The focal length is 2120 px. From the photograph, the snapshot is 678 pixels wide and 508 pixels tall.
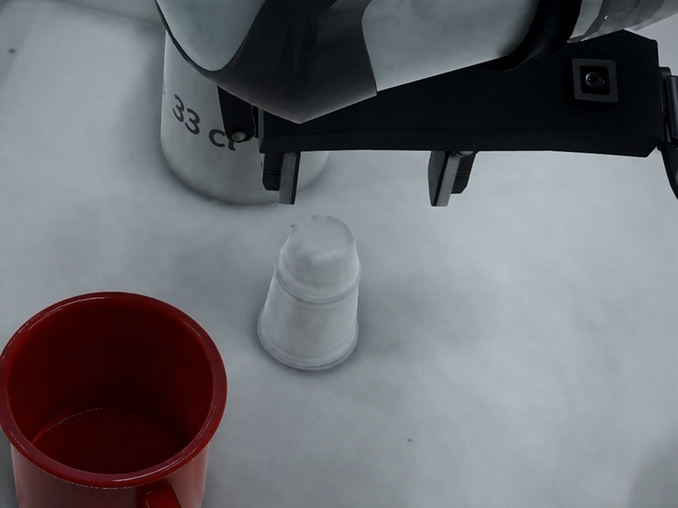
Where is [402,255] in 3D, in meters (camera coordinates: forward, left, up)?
(0.986, -0.030, -0.001)

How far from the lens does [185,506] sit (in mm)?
865

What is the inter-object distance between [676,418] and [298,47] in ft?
1.497

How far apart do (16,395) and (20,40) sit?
248 millimetres

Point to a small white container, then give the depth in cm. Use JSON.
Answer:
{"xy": [303, 297], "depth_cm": 90.6}

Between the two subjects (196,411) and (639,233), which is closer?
(196,411)

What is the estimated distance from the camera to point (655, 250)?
1003 millimetres

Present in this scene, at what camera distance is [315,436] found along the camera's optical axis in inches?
36.36

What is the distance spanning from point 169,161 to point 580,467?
24.2 cm

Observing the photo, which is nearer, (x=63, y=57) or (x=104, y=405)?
(x=104, y=405)

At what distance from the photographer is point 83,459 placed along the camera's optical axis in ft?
2.967

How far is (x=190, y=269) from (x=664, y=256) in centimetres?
22.4

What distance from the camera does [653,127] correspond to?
2.250 feet

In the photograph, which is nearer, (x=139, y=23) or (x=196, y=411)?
(x=196, y=411)

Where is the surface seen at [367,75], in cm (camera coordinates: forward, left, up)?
(56.1, -0.8, 4.7)

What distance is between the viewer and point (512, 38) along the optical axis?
0.578 metres

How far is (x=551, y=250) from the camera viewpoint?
3.270ft

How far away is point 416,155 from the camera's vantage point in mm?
1023
